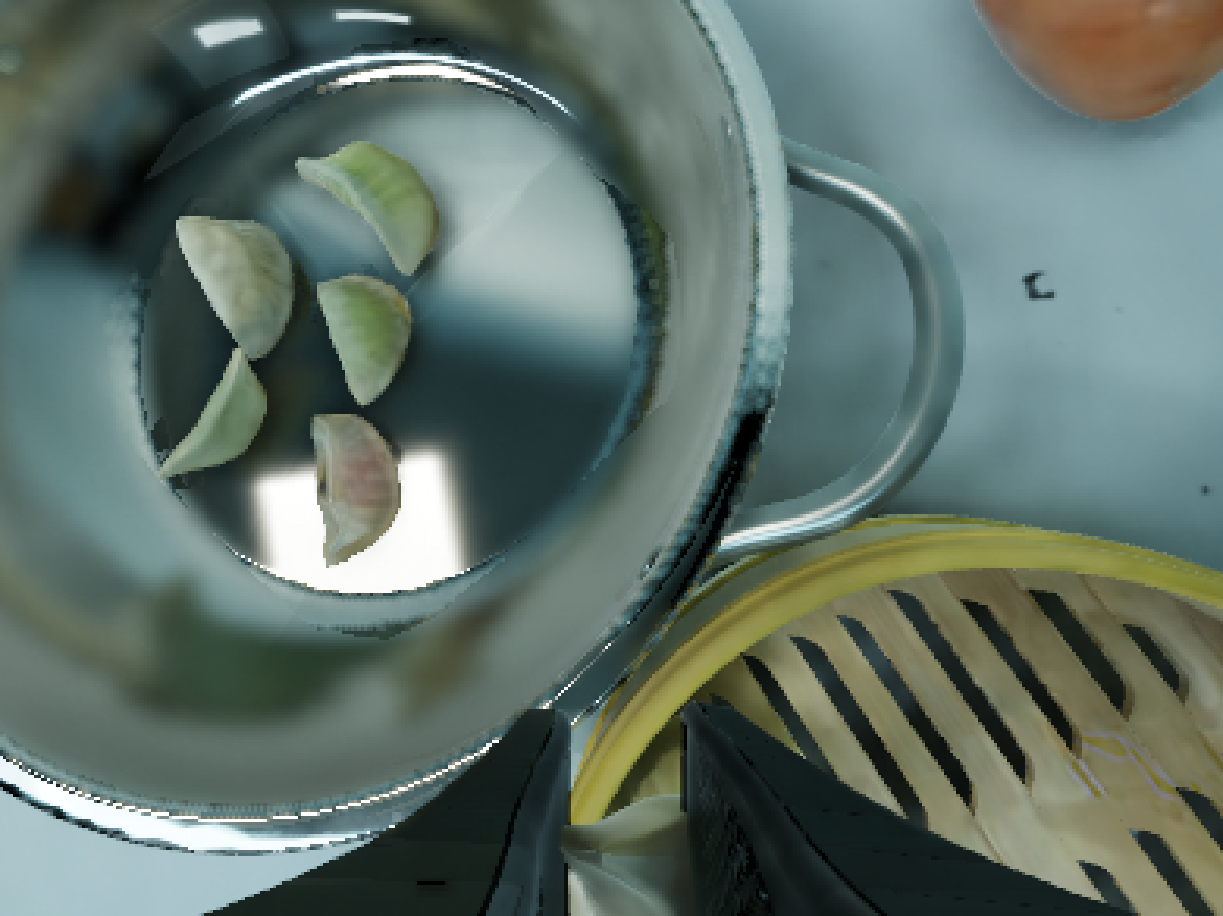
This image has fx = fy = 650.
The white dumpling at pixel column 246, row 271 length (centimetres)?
4.7 centimetres

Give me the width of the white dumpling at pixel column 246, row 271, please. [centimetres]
3.2 centimetres

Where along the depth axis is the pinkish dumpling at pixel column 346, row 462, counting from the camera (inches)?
8.5 inches

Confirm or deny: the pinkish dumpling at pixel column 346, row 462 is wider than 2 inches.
no

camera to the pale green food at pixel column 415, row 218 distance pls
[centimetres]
22.9 centimetres

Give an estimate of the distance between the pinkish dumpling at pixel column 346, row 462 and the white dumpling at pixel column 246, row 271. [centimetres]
7.7 centimetres

